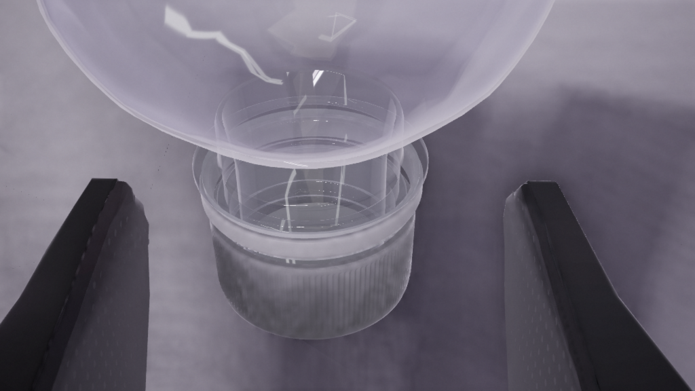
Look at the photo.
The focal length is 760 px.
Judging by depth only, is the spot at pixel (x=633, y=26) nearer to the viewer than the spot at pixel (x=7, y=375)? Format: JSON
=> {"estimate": false}
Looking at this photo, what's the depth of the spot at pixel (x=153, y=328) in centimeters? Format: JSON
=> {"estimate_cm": 18.6}
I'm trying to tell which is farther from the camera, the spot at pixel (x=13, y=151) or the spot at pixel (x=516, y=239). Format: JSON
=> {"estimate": "spot at pixel (x=13, y=151)"}
